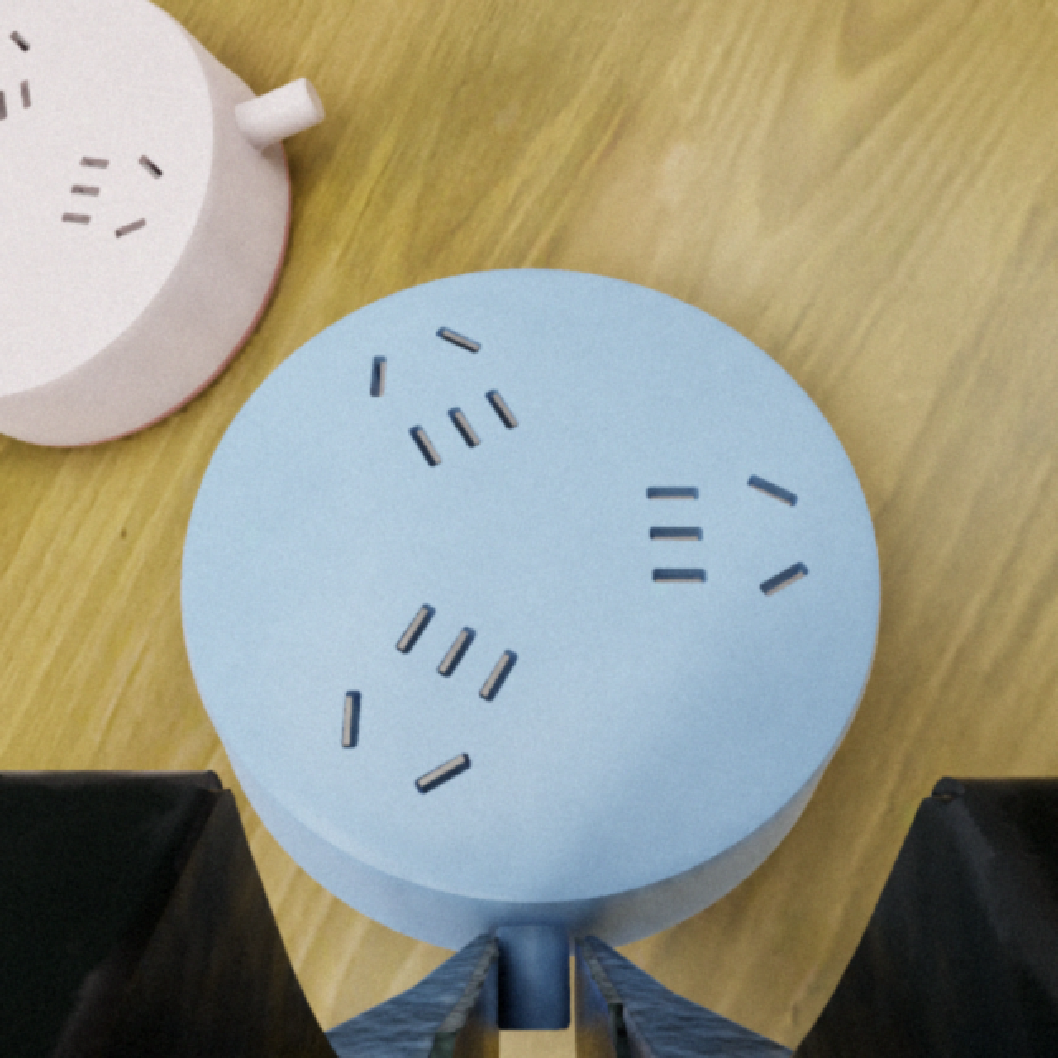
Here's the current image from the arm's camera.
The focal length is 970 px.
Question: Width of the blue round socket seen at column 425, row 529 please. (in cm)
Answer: 9.8 centimetres

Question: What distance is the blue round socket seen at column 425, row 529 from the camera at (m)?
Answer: 0.134 metres

